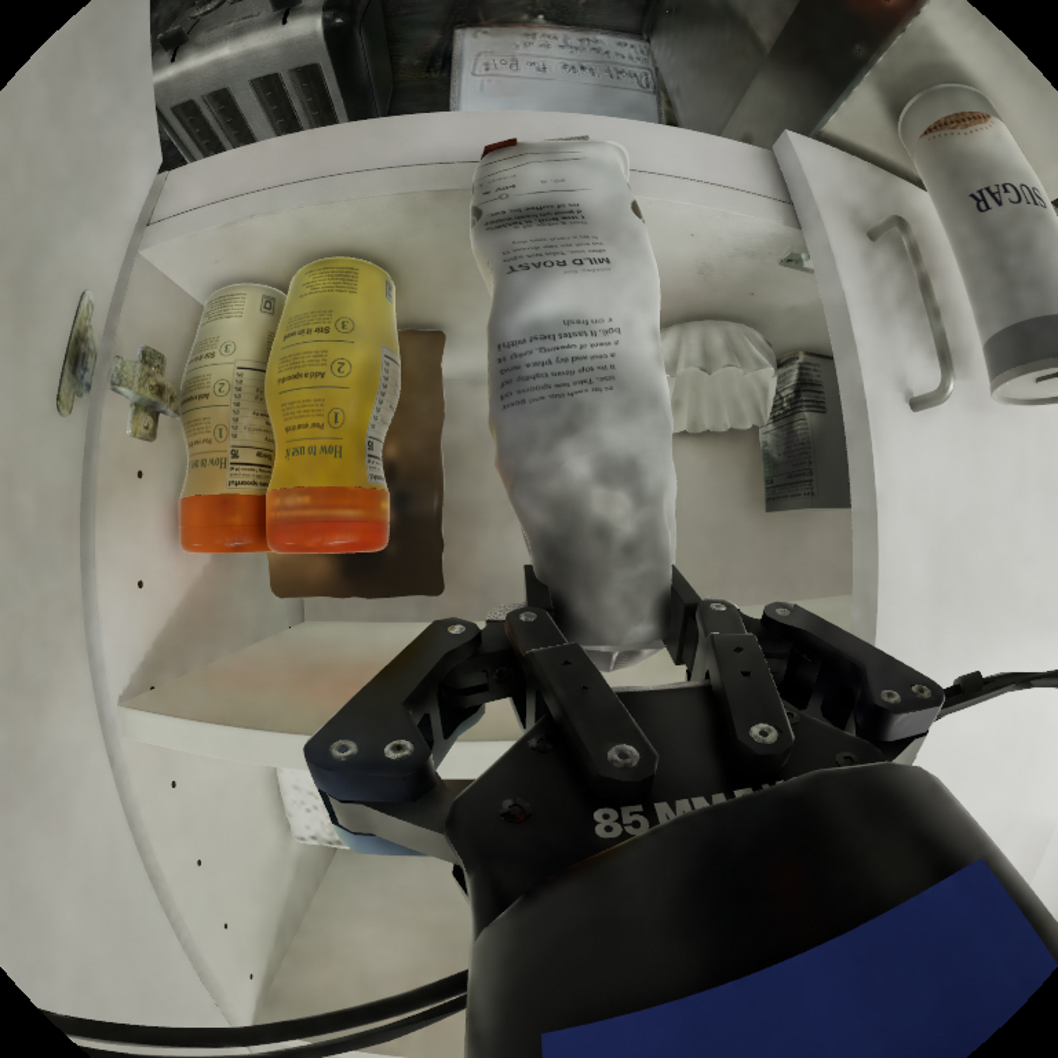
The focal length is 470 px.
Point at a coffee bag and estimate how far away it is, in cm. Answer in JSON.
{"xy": [579, 436], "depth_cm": 14.9}
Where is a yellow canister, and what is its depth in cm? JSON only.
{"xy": [329, 389], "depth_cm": 22.5}
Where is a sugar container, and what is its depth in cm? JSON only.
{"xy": [1004, 329], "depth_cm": 12.6}
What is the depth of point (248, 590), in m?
0.346
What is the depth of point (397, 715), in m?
0.083
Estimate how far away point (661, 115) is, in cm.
43.6
